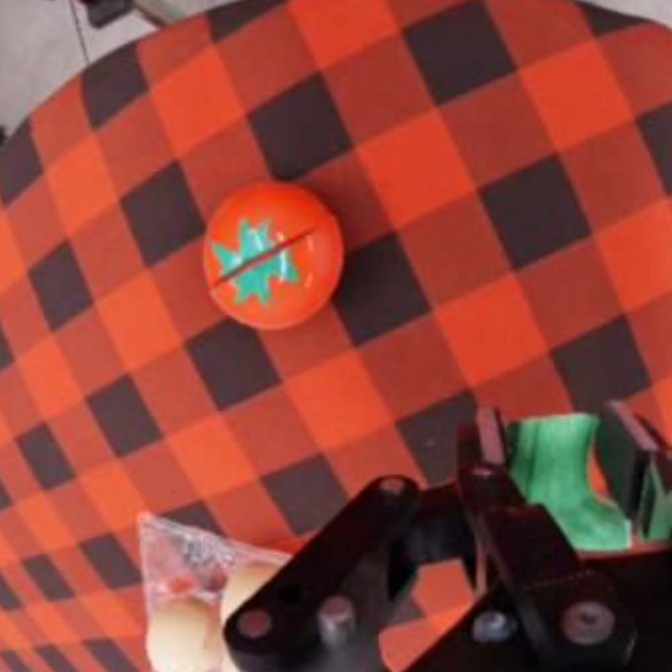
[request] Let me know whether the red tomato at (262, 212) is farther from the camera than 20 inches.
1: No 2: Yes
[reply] 1
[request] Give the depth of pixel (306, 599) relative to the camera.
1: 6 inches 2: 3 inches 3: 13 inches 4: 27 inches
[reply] 2
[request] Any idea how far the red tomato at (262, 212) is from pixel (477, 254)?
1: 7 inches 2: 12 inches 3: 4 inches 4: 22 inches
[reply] 3
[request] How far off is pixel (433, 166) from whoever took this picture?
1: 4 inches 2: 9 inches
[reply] 2
